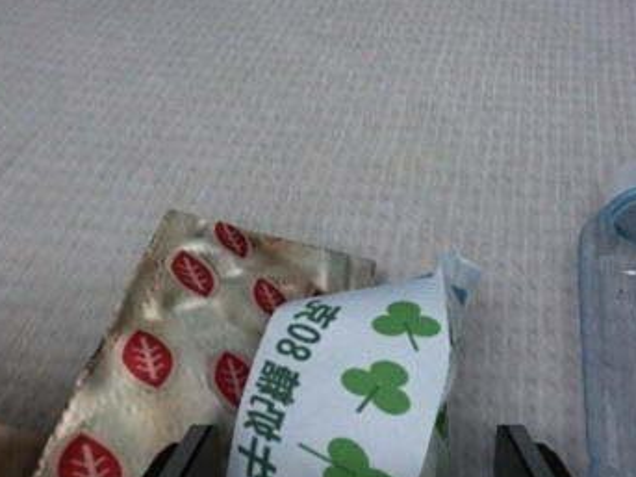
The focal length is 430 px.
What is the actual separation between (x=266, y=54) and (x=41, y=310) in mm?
212

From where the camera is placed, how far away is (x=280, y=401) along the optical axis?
5.11 inches

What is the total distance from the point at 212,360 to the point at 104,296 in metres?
0.08

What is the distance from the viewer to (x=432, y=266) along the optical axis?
0.21 m

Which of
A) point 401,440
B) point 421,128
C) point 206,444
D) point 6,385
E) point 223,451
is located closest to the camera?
point 401,440

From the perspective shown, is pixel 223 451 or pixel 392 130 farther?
pixel 392 130

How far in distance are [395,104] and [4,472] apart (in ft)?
0.83

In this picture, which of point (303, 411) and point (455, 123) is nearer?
point (303, 411)

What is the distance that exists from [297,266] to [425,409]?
9.7 centimetres

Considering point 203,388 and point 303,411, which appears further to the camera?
point 203,388

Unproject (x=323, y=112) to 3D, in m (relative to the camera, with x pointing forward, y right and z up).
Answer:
(0.278, 0.005, 0.079)

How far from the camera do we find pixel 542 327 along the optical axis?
188 millimetres

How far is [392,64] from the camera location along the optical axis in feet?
0.99

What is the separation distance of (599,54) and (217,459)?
342 mm

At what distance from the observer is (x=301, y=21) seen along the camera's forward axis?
33.6cm

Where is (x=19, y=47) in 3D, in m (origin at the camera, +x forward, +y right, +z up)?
(0.332, -0.205, 0.132)

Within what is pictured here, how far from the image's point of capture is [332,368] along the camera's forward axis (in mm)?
126

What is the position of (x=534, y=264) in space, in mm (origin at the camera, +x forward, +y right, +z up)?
(206, 108, -13)

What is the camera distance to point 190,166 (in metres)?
0.26

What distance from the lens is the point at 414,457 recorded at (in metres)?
0.10

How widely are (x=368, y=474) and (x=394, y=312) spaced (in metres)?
0.04

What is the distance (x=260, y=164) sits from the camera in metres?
0.26

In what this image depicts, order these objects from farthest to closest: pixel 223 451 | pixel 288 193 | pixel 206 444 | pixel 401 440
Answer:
pixel 288 193 → pixel 223 451 → pixel 206 444 → pixel 401 440
